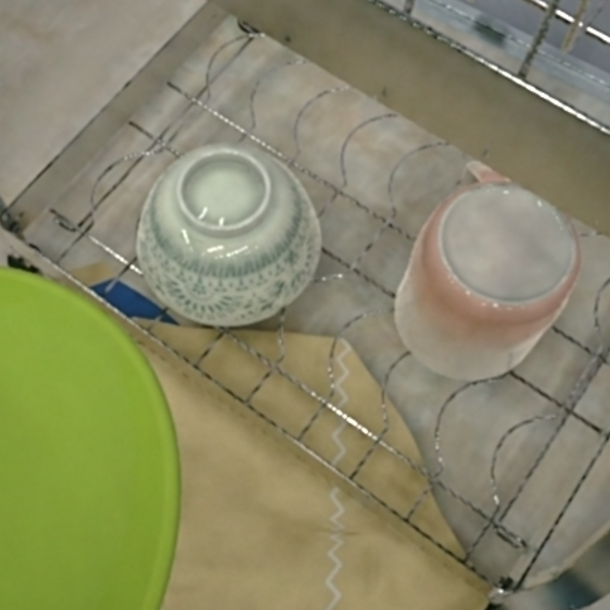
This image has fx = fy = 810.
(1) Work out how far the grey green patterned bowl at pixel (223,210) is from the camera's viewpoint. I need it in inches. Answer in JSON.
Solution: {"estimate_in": 18.1}
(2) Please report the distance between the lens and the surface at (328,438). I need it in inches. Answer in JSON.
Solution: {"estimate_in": 19.8}
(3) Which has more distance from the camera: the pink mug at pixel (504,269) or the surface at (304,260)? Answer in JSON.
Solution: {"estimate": "surface at (304,260)"}
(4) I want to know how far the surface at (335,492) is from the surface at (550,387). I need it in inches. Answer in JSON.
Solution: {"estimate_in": 6.4}
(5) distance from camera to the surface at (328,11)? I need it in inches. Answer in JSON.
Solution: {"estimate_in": 7.6}
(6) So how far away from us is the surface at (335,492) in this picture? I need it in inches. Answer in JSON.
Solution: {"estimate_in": 19.3}
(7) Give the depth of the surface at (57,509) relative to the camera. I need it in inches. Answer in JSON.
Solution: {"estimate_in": 6.7}
